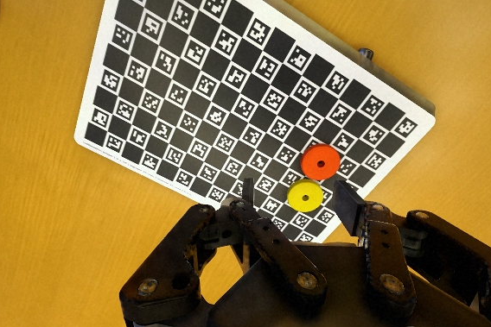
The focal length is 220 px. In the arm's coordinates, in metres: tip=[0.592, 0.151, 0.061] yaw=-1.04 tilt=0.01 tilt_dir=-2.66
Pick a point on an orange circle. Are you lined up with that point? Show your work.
Orange circle: pixel (322, 148)
Spot straight below the gripper: (281, 158)
Offset right in the picture ≈ 0.037 m
Offset up in the picture ≈ 0.015 m
Picture right, in the arm's axes = (cos(yaw), sin(yaw)) = (cos(-1.04), sin(-1.04)) = (0.506, -0.862)
Picture up, in the arm's axes = (-sin(yaw), cos(yaw)) = (0.862, 0.506)
Move = offset right · picture right + offset up · picture up = 0.037 · (0.506, -0.862) + 0.015 · (0.862, 0.506) = (0.032, -0.024) m
Goal = tip + move = (0.592, 0.151) + (0.032, -0.024) = (0.624, 0.127) m
Distance to move = √(0.032² + (-0.024)²) = 0.040 m
Lined up (within 0.02 m)? 0.040 ≥ 0.02, so no
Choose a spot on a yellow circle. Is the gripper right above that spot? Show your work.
Yellow circle: pixel (296, 202)
Spot straight below the gripper: (281, 158)
Offset right in the picture ≈ 0.019 m
Offset up in the picture ≈ -0.047 m
Picture right, in the arm's axes = (cos(yaw), sin(yaw)) = (cos(-1.04), sin(-1.04)) = (0.506, -0.862)
Picture up, in the arm's axes = (-sin(yaw), cos(yaw)) = (0.862, 0.506)
Move = offset right · picture right + offset up · picture up = 0.019 · (0.506, -0.862) + (-0.047) · (0.862, 0.506) = (-0.031, -0.040) m
Goal = tip + move = (0.592, 0.151) + (-0.031, -0.040) = (0.561, 0.111) m
Distance to move = √((-0.031)² + (-0.040)²) = 0.051 m
Lined up (within 0.02 m)? 0.051 ≥ 0.02, so no
